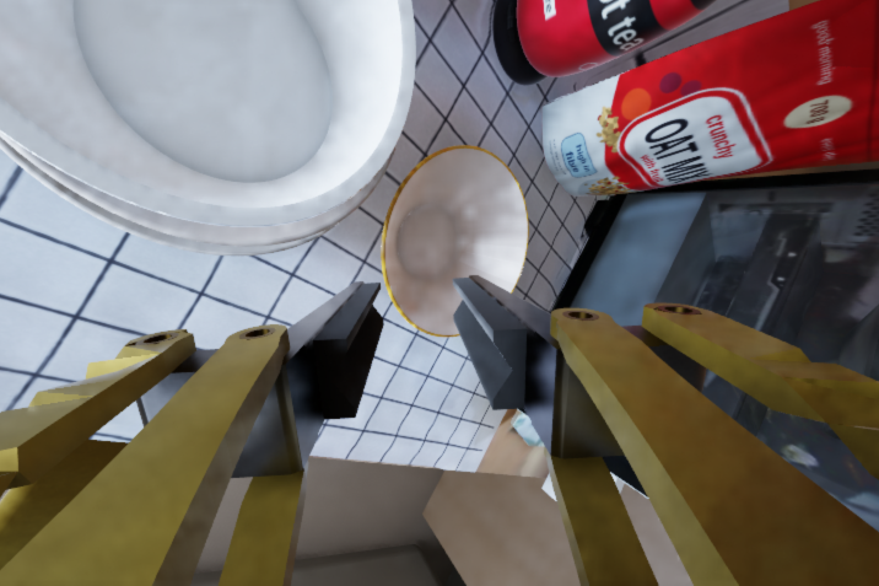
To point right at the white bowl near (481, 236), I need to shift 6.8 cm to the right and 2.5 cm up.
Relative to where the gripper currently aims, the red cereal bag near (814, 59) lies 25.7 cm to the right and 13.9 cm up.
The approach-axis offset between the TCP and the white bowl near (481, 236) is 16.7 cm.
The distance from the fingertips to pixel (710, 52) is 27.2 cm.
Horizontally, pixel (328, 186) is offset from the gripper to the left.
